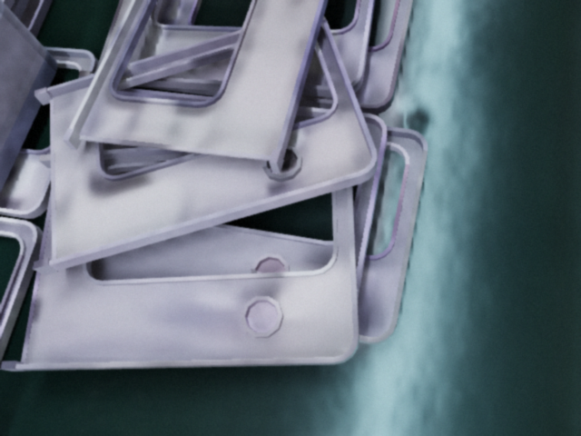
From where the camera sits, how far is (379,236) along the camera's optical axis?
16.6cm

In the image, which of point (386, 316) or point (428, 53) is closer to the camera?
point (386, 316)

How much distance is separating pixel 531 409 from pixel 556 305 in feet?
0.094

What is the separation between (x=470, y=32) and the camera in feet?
0.611

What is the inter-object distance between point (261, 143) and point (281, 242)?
2.9 cm

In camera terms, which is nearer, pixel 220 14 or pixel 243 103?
pixel 243 103

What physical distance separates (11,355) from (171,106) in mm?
92

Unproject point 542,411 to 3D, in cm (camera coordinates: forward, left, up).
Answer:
(14.2, -6.5, -5.0)

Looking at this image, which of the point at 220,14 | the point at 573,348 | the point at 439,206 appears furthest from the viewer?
the point at 220,14

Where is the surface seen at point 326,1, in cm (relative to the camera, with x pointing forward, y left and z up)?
(17.6, -1.1, 6.9)

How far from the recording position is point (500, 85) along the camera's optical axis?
17.7 cm

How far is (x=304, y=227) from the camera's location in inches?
6.76

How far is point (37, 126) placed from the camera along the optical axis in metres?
0.203

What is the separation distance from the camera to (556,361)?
146 millimetres

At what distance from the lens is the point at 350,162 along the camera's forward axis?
0.506ft

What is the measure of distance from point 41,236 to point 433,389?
0.433 feet

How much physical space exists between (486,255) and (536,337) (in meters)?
0.026

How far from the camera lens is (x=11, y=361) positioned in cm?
15.3

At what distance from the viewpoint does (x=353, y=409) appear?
0.494 ft

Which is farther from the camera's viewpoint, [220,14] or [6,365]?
[220,14]

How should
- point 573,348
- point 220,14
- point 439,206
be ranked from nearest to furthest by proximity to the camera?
point 573,348 < point 439,206 < point 220,14

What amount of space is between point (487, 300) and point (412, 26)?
0.318 feet

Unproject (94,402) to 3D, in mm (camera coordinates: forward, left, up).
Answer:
(163, 58, -55)
